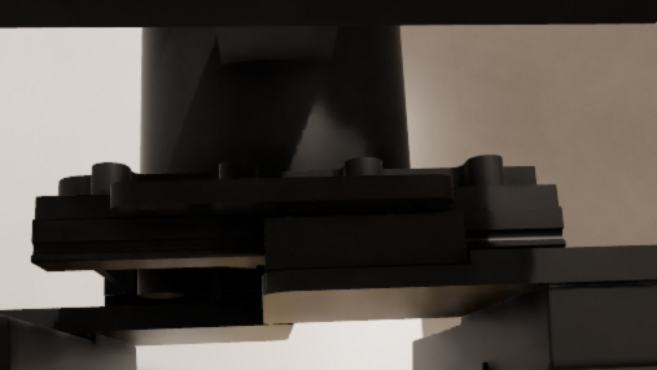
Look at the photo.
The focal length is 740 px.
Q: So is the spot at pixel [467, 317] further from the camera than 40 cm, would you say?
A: no
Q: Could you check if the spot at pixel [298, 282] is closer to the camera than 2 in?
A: no
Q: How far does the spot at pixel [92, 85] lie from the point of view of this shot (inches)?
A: 14.7 in
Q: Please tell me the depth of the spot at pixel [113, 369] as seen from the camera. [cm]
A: 16.2 cm
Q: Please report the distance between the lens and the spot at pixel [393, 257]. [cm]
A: 10.5 cm
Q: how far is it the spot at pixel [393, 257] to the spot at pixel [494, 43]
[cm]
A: 151.8 cm
